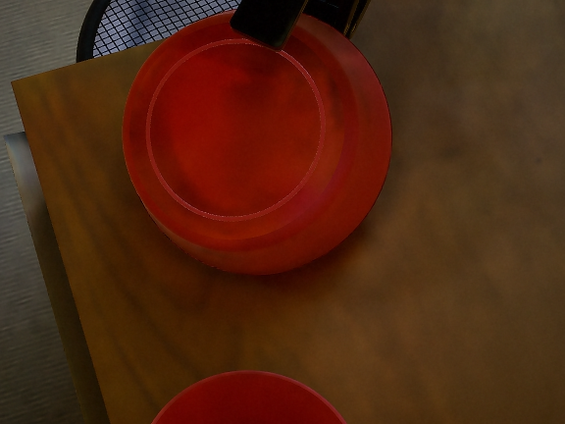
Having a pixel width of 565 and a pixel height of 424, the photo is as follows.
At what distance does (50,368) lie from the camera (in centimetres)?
126.2

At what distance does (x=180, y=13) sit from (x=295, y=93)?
1.824 ft

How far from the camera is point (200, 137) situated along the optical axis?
459 mm

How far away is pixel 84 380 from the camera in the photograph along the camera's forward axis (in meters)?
0.523

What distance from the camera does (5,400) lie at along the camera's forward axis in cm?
124.5

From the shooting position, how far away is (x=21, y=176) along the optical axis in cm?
56.7

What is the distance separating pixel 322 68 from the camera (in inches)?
17.87

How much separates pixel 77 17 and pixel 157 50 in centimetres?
103.4

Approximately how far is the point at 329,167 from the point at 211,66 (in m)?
0.064

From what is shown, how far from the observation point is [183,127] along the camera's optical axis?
46.1 centimetres

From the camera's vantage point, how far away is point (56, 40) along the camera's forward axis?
56.90 inches

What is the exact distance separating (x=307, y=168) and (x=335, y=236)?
44mm

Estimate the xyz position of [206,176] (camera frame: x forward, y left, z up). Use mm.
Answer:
(458, 31, 14)

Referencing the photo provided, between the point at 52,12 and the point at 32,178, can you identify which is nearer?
the point at 32,178

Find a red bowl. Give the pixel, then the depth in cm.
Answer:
(264, 197), 45.3 cm

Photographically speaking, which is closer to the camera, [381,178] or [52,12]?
[381,178]

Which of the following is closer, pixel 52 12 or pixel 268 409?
pixel 268 409

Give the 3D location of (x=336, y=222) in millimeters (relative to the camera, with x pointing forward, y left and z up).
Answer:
(474, -23, -4)
